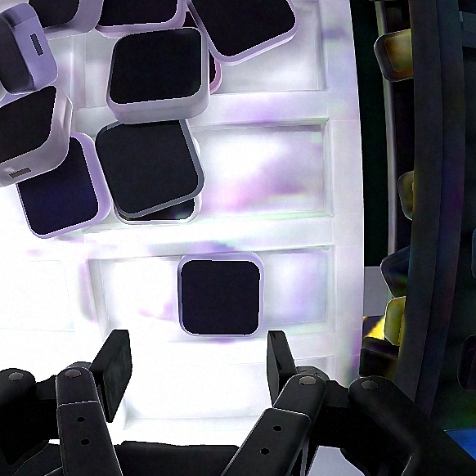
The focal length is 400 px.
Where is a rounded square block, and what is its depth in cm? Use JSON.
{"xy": [147, 182], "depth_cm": 18.5}
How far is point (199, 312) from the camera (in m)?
0.211
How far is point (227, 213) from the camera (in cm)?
22.0
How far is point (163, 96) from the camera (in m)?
0.164
